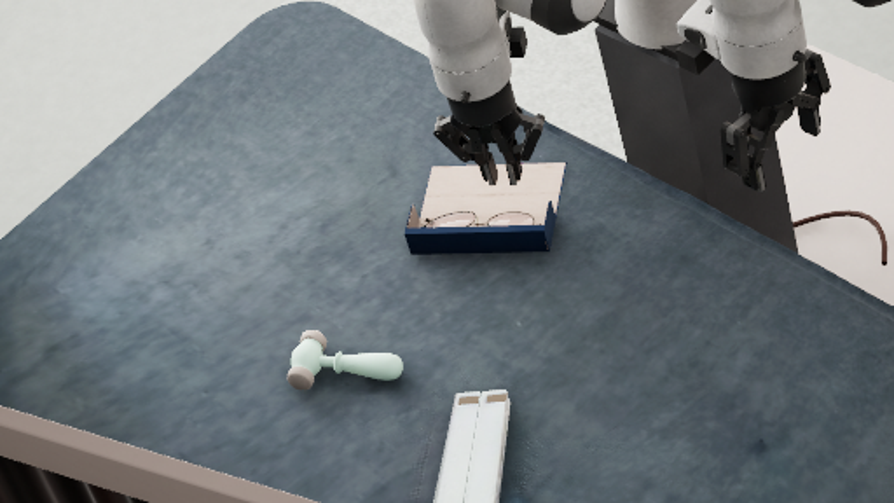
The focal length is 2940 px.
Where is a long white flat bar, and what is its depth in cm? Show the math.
Position in the image: (468, 454)
Edge pixels: (445, 443), (504, 450)
Apparent size = √((504 − 445)² + (450 − 443)²) = 59 px
True size ≈ 6.8 cm
Depth = focal length × true size ÷ apparent size = 2940 × 6.8 ÷ 59 = 338.8 cm
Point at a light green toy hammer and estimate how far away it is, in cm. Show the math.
Position in the image: (304, 376)
Edge pixels: (292, 359), (401, 359)
Apparent size = 401 − 292 = 109 px
True size ≈ 12.8 cm
Depth = focal length × true size ÷ apparent size = 2940 × 12.8 ÷ 109 = 345.2 cm
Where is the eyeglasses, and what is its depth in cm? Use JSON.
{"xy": [468, 217], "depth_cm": 349.5}
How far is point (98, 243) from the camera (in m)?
3.634
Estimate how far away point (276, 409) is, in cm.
338.4
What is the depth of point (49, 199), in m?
3.707
